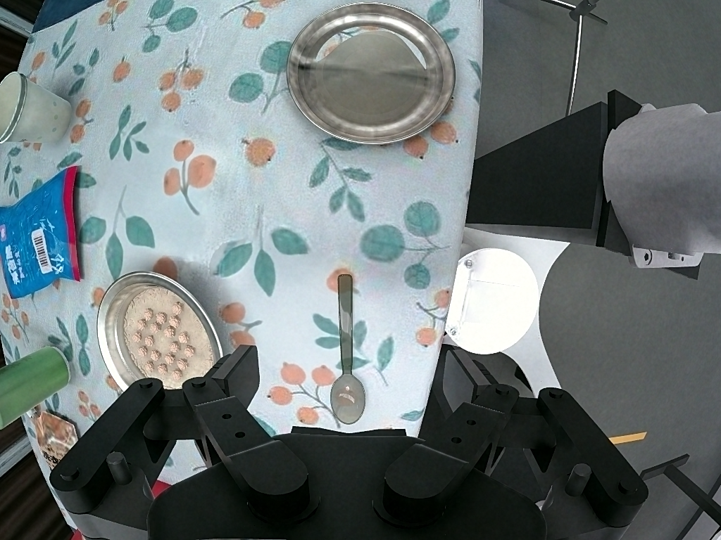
From the lens, point 671,115 is about 18.2cm away.
In camera coordinates, the blue snack bag located at 41,225 has a depth of 22.8cm.
The distance from the camera to the shiny metal dish located at 360,93 is 24.6cm.
The green can located at 42,383 sits 22.5cm from the camera.
Measured from the camera, the spoon located at 347,408 is 28.1cm away.
From the look of it, the white paper cup located at 46,115 is 19.7cm from the camera.
Seen from the camera, of point 505,489 and point 320,332 the further one is point 320,332.
